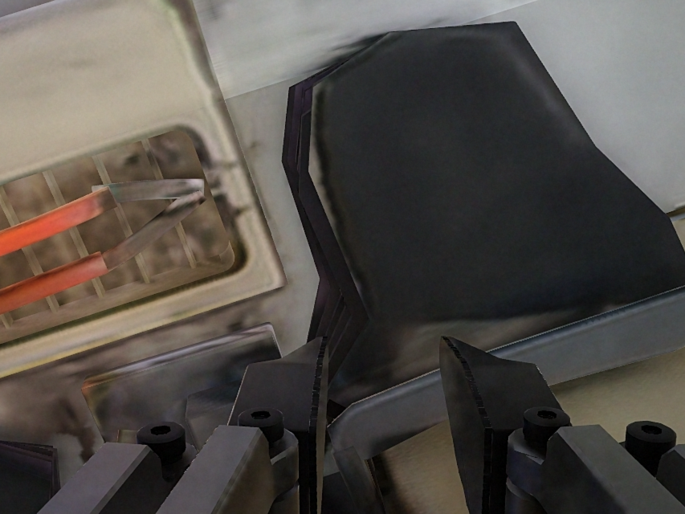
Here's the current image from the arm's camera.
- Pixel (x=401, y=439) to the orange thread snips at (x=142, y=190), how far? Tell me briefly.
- Approximately 111 millimeters.
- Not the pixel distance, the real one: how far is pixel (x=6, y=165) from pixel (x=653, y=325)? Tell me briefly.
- approx 199 millimeters
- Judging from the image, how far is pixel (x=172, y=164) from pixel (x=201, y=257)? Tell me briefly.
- Around 34 millimeters.
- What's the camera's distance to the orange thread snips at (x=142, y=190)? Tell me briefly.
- Roughly 249 millimeters from the viewpoint.
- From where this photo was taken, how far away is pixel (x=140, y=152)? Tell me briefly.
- Its depth is about 257 millimeters.
